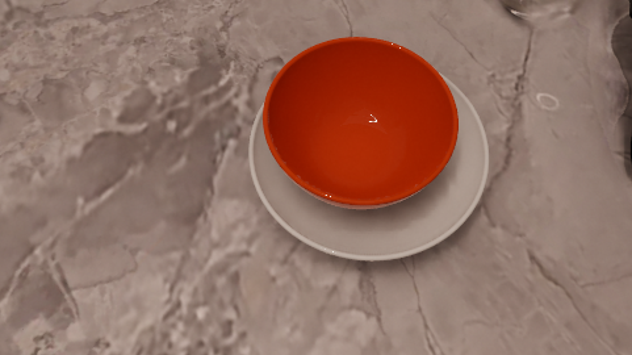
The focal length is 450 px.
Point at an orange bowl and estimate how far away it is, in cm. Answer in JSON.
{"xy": [354, 120], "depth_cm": 31.3}
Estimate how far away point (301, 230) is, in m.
0.27
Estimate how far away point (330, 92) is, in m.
0.30
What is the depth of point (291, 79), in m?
0.28
